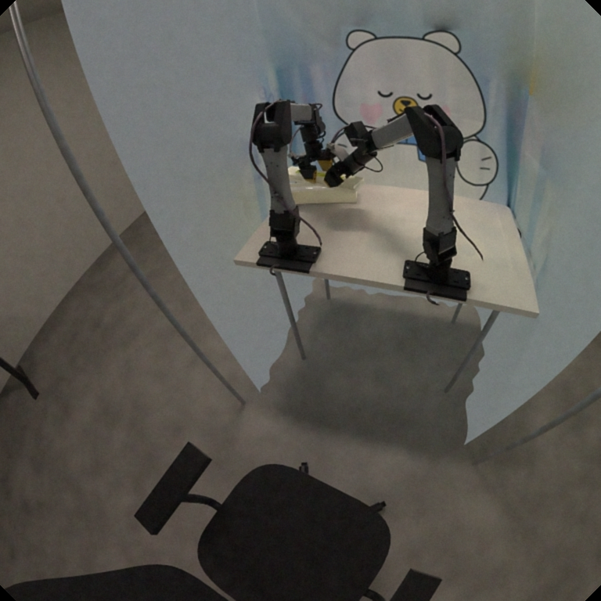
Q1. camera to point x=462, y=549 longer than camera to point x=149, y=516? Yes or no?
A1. yes

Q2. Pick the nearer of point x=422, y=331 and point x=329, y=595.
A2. point x=329, y=595

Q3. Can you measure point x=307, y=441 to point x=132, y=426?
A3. 40.1 inches

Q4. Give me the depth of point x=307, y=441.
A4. 47.2 inches

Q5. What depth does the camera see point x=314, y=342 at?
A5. 61.0 inches

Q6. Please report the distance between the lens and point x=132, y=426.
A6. 52.9 inches

